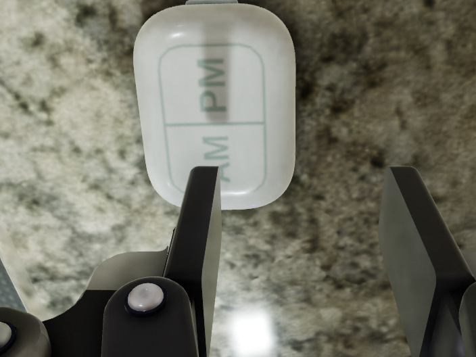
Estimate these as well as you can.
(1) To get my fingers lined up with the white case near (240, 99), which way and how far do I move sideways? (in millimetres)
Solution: left 15
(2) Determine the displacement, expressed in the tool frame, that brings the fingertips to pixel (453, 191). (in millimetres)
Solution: right 55, down 24 and forward 41
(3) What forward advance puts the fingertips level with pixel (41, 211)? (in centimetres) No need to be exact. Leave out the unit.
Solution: 4
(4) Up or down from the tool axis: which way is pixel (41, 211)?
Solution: down
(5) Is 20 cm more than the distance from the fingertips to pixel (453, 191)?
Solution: yes
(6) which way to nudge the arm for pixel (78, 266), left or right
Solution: left
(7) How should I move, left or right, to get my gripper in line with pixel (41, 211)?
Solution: left
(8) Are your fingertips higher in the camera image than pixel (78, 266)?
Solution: yes
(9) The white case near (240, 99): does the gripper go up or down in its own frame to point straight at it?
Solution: up
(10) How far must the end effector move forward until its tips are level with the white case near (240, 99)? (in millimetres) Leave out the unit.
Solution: 24
